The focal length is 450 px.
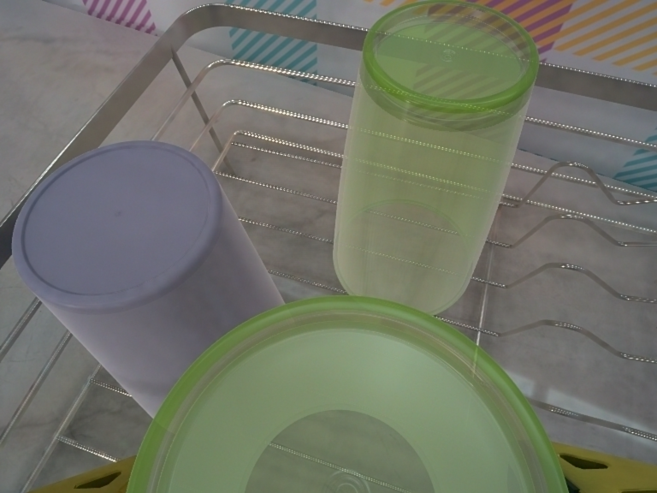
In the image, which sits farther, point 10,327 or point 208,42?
point 208,42

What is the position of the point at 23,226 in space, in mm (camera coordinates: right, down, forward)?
(-89, -6, 130)

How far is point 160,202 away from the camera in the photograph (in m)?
0.134

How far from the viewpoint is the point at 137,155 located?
145 millimetres

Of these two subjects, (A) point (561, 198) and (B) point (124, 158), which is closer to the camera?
(B) point (124, 158)

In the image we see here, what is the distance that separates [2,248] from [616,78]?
29.8 centimetres

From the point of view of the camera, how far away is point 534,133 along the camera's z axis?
35.7 centimetres

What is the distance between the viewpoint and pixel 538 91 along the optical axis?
32.8 centimetres

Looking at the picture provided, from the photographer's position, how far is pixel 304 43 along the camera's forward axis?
1.252ft

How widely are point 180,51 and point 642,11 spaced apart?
36.2cm

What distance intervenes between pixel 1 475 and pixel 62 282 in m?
0.190

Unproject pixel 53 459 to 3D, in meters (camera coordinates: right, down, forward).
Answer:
(-0.148, 0.114, 0.240)

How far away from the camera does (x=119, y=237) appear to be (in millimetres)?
128

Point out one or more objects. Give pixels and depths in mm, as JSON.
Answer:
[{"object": "silver wire dish rack", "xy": [334, 37], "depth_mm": 258}, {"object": "large green cup", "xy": [435, 121], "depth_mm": 140}]

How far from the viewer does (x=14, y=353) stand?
270 mm

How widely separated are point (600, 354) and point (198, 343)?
0.242 m

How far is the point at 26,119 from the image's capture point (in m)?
0.373

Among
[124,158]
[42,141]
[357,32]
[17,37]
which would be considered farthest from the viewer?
[17,37]
